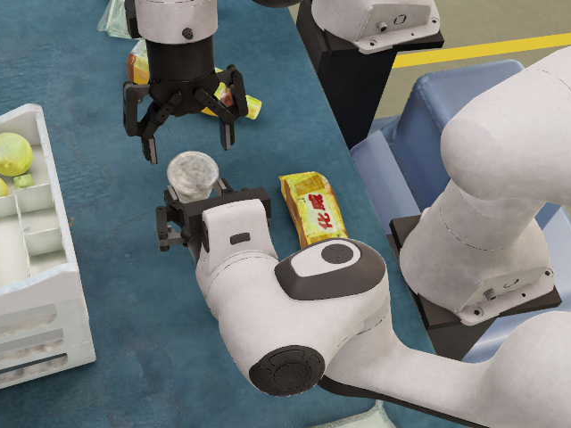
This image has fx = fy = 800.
<question>Distance of the yellow snack package at (302, 192) from the lens?
a. 1.129 metres b. 0.532 metres c. 0.118 metres d. 0.251 metres</question>
<answer>a</answer>
<question>Checking: how far is the larger yellow-green ball at (5, 157) from my camera right now?
a. 3.690 metres b. 0.874 metres c. 1.796 metres</question>
<answer>b</answer>
<question>The point at (233, 78) further away than the point at (309, 205)?
a. Yes b. No</question>
<answer>b</answer>
<question>I'm checking: the point at (281, 122) further than 0.6 metres from the camera?
a. No b. Yes</question>
<answer>b</answer>
<question>How far is the yellow snack package at (302, 192) located from the larger yellow-green ball at (5, 157)?
a. 0.416 metres b. 0.733 metres</question>
<answer>a</answer>
<question>Less than 0.4 metres from the camera: is that where the point at (29, 401) is?
a. Yes b. No</question>
<answer>b</answer>
<question>Does the point at (322, 160) sit beyond the 0.6 metres mark from the camera?
a. Yes b. No</question>
<answer>a</answer>
<question>How far is the point at (233, 78) away from the point at (281, 122)?
a. 0.314 metres b. 0.581 metres</question>
<answer>a</answer>
